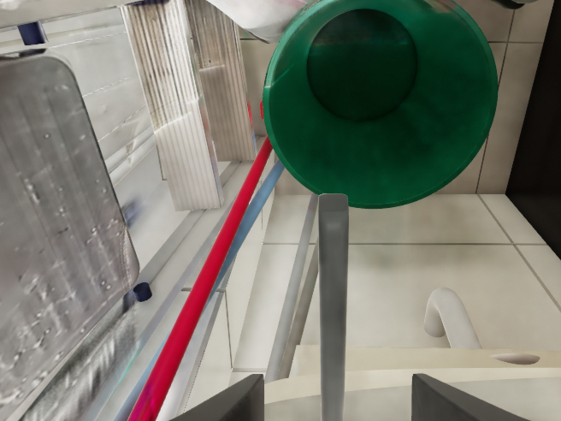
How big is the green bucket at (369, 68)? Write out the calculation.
Actual size ≈ 39.1 cm
Edge pixels: (295, 179), (464, 10)
Apparent size = √((464 - 295)² + (179 - 10)²) = 239 px
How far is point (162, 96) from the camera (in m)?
0.564
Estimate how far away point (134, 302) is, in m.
0.447
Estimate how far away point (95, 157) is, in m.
0.375
